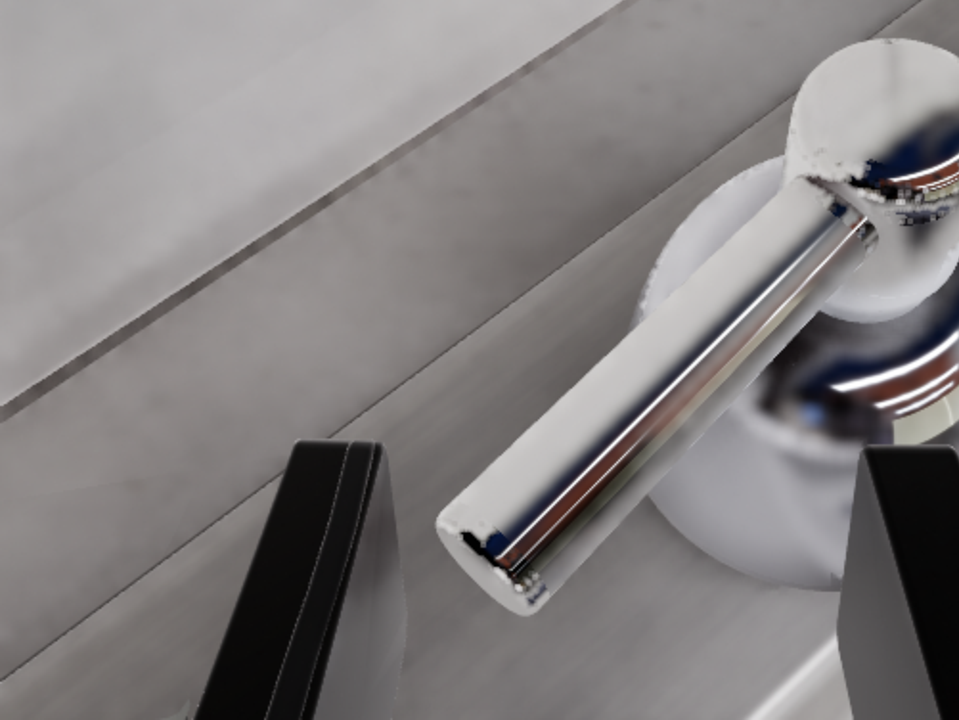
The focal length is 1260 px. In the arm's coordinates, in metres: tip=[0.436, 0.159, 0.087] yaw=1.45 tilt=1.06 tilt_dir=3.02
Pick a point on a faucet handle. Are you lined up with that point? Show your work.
Faucet handle: pixel (915, 133)
Spot straight below the gripper: (624, 705)
Gap right in the image ≈ 0.028 m
Gap up in the image ≈ 0.039 m
Image right, in the arm's axes = (cos(yaw), sin(yaw)) = (cos(1.45), sin(1.45)) = (0.121, 0.993)
Image up, in the arm's axes = (-sin(yaw), cos(yaw)) = (-0.993, 0.121)
Move = gap right · image right + gap up · image up = 0.028 · (0.121, 0.993) + 0.039 · (-0.993, 0.121) = (-0.035, 0.033) m
New position = tip + move = (0.436, 0.159) + (-0.035, 0.033) = (0.401, 0.192) m
Length of the move = √((-0.035)² + 0.033²) = 0.048 m
Lined up (within 0.02 m)? 0.048 ≥ 0.02, so no
